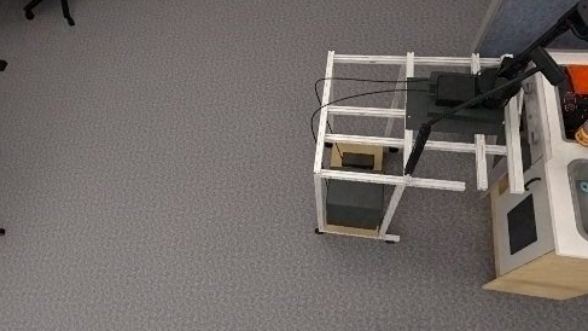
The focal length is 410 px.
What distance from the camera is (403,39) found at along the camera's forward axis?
7.540ft

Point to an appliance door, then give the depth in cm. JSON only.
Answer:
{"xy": [514, 215], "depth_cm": 147.6}

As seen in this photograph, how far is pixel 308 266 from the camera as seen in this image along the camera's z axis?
1.818 metres

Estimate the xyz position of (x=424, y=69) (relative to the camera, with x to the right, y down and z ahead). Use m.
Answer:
(0.658, -0.498, 2.204)

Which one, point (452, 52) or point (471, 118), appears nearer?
point (471, 118)

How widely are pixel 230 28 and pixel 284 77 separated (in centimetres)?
52.3

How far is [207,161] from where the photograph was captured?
81.67 inches

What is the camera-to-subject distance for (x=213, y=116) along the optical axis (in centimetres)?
218.8

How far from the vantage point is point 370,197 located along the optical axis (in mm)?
1563

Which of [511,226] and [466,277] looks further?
[466,277]

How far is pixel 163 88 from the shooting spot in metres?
2.297

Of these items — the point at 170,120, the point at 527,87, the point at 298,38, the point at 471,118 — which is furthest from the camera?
the point at 298,38

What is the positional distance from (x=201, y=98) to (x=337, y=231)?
106.9 cm

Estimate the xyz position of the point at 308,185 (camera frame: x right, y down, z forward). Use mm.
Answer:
(58, 94, 1978)

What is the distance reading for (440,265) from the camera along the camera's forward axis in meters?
1.788

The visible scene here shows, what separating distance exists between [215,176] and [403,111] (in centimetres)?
104.4

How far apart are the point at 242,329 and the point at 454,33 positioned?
1844mm

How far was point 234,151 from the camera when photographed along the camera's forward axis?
82.12 inches
